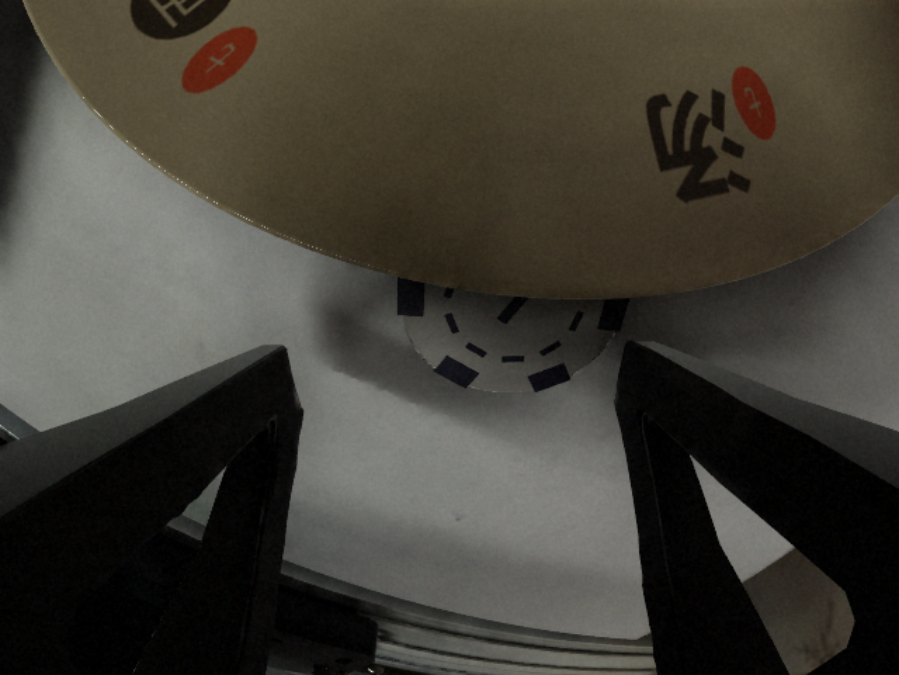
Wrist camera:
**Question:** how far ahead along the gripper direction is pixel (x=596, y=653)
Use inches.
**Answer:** Something like 0.7 in.

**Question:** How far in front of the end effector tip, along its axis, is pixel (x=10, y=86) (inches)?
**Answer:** Approx. 0.4 in.

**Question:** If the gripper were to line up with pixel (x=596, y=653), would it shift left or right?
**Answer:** Looks like right.

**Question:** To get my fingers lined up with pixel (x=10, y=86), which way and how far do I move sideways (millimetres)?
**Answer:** My estimate is 90 mm left.

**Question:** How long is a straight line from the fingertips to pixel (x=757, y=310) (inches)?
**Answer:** Around 2.4 in to pixel (x=757, y=310).

